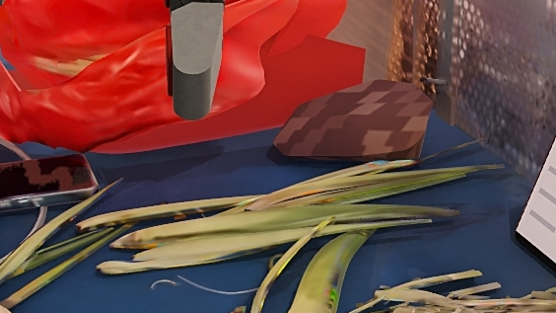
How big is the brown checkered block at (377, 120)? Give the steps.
Physical size ~ 12.2 cm
Endpoints: (288, 117), (427, 122)
Size in the image = sqrt((427 - 288)**2 + (122 - 117)**2) = 139 px
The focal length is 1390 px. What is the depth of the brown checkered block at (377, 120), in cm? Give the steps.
Depth = focal length * physical size / size in the image = 1390 * 12.2 / 139 = 122.0 cm
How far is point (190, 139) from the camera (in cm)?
124.7
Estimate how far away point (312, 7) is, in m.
1.185
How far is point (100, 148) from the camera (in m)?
1.227
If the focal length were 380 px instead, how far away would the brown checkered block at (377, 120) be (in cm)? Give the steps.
Depth = focal length * physical size / size in the image = 380 * 12.2 / 139 = 33.4 cm
